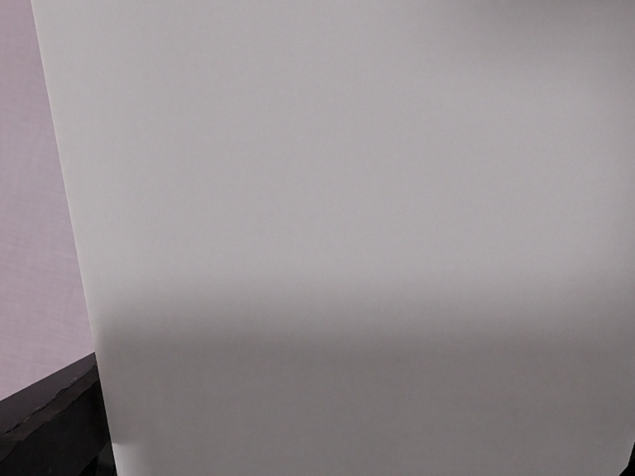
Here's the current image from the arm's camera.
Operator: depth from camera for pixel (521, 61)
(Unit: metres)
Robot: Somewhere near 0.063 m.
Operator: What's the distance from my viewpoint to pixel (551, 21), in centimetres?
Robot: 6.2 cm or so.
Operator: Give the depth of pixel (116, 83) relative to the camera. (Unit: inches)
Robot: Roughly 2.5 in.
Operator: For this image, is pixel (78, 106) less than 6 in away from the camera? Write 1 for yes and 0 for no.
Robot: 1
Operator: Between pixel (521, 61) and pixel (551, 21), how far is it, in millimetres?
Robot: Roughly 4 mm.
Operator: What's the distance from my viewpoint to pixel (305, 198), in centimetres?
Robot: The depth is 6.9 cm.
